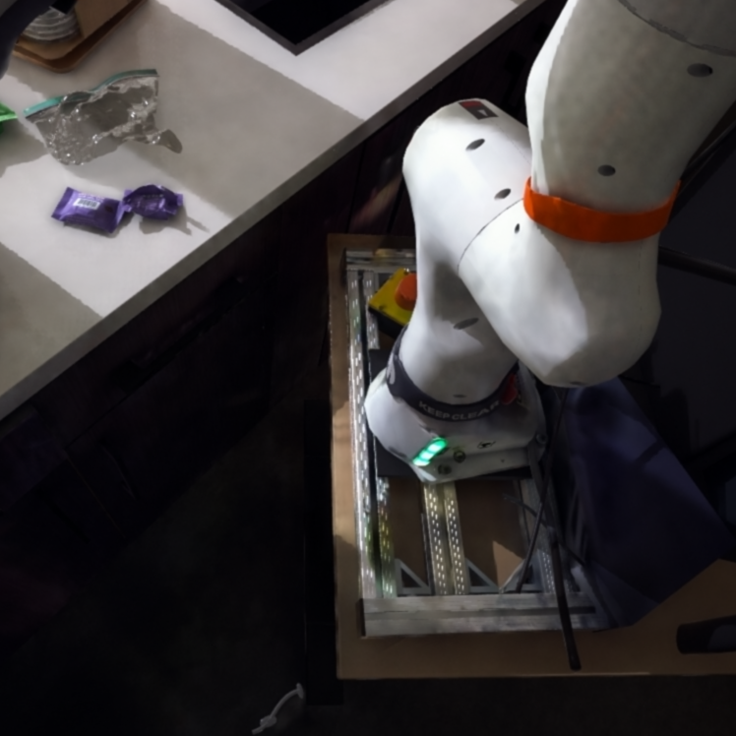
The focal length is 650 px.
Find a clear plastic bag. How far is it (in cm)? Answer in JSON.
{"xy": [125, 108], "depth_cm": 83.2}
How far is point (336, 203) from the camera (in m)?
1.01
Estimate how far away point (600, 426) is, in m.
0.76
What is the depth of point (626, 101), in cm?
34.7
